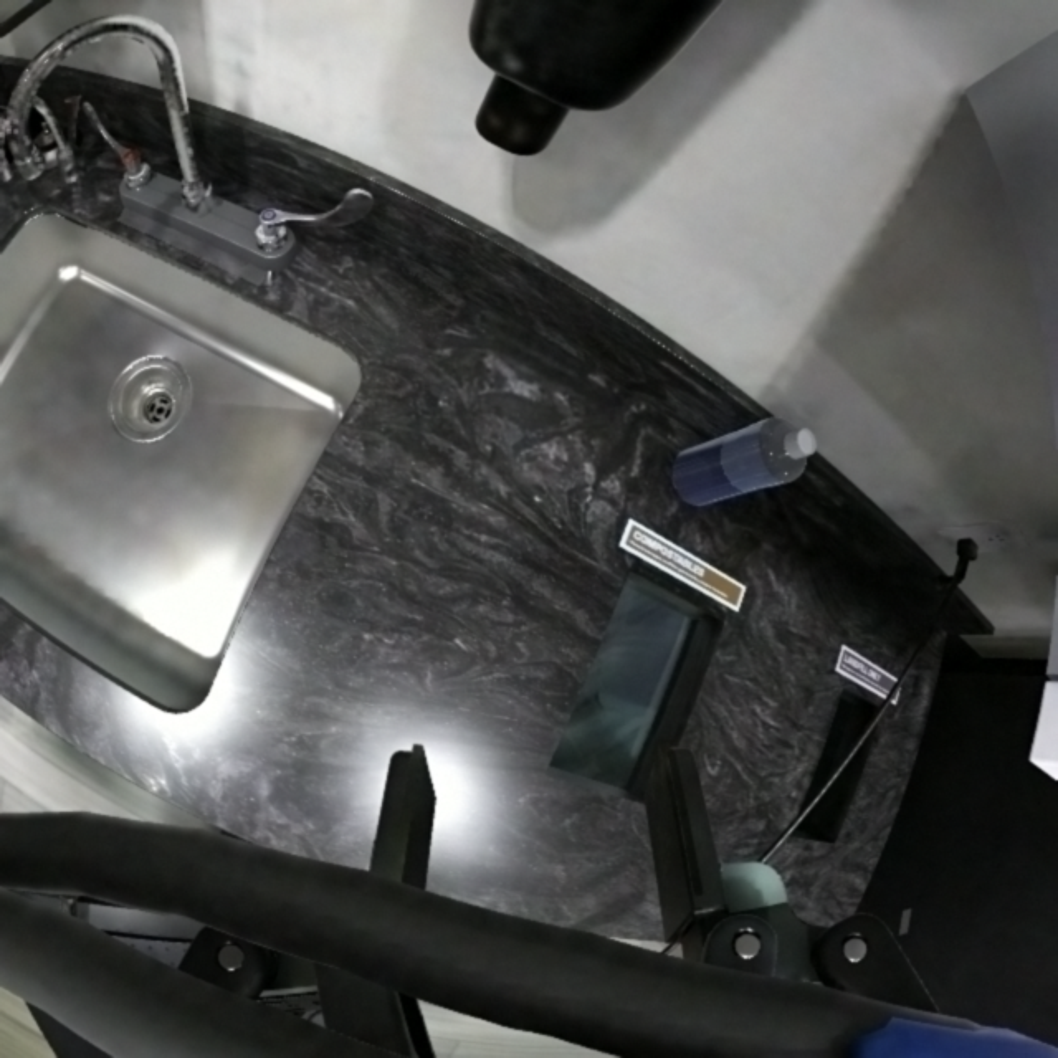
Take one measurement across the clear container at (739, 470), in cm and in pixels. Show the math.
Physical size ≈ 6.1 cm
Opposite edges: (727, 434), (747, 492)
Size in pixels = √((747 − 727)² + (492 − 434)²) = 61 px
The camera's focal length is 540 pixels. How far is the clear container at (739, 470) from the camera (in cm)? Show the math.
Depth = focal length × physical size / size in pixels = 540 × 6.1 / 61 = 54.0 cm
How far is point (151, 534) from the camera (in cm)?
53.1
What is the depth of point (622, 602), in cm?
84.6
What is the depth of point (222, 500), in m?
0.57
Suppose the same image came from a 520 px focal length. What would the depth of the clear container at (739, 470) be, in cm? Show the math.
Depth = focal length × physical size / size in pixels = 520 × 6.1 / 61 = 52.0 cm
